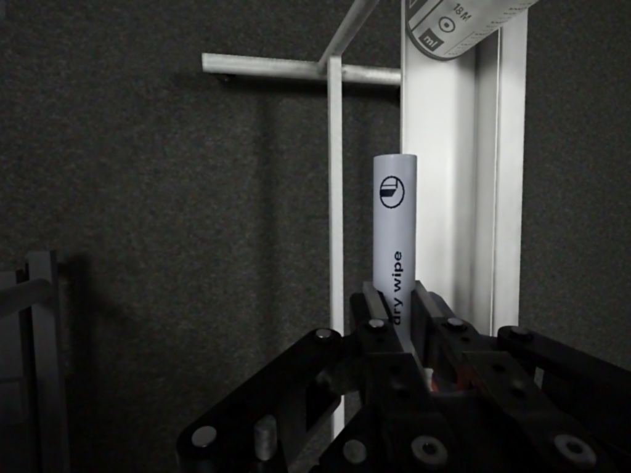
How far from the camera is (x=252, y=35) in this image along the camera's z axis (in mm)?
876

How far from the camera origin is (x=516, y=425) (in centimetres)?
7.2

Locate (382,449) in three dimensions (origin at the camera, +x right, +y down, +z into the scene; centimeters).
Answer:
(1.4, 4.5, 7.4)

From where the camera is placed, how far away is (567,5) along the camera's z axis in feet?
3.578

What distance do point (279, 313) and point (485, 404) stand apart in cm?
88.4

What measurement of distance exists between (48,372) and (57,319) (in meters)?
0.112

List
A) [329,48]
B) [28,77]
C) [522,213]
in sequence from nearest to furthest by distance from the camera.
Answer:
[329,48] → [28,77] → [522,213]

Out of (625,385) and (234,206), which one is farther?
(234,206)

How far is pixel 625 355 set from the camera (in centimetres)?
125.2

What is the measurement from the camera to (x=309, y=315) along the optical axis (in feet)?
3.159

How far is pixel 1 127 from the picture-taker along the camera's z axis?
0.766 metres

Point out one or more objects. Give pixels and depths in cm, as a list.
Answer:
- marker (395, 201): 14.7 cm

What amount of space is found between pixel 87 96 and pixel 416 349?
0.937m

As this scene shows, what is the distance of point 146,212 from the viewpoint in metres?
0.847

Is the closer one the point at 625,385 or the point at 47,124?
the point at 625,385

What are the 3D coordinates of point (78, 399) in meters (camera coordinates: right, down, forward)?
(-0.566, 0.389, 0.840)

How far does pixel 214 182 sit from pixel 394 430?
87.0 cm

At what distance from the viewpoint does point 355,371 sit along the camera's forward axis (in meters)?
0.116
